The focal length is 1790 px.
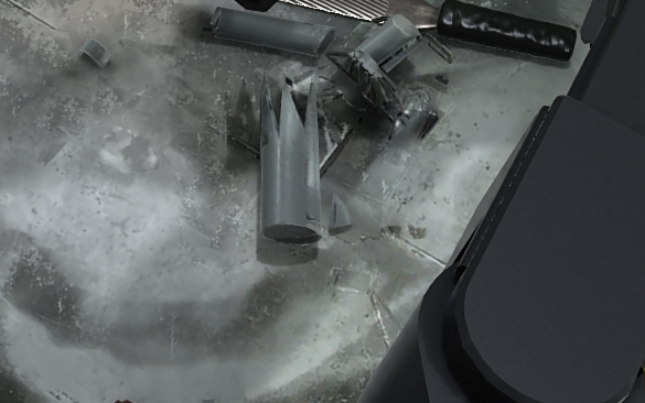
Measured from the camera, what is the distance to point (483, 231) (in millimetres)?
748

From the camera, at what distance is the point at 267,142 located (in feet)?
3.614

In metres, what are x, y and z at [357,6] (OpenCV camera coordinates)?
(0.023, -0.128, 1.171)

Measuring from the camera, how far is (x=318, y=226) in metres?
1.084

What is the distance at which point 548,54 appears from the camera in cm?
114.9

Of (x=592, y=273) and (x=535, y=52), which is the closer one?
(x=592, y=273)

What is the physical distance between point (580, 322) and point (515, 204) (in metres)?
0.059

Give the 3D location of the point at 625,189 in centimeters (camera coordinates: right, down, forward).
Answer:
(13.0, -0.5, 77.6)

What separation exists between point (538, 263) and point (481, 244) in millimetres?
25

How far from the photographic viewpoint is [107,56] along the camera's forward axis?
116.0 cm

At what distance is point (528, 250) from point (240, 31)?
0.452 meters

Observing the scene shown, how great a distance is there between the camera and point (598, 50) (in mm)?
880

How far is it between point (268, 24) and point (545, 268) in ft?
1.483

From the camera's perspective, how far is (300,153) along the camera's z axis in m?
1.093

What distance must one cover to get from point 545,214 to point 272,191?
1.159ft

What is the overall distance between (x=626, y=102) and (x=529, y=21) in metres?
0.318

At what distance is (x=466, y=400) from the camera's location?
71.0cm

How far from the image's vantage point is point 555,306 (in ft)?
2.380

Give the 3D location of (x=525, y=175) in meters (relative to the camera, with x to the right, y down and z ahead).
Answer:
(0.086, -0.011, 0.763)
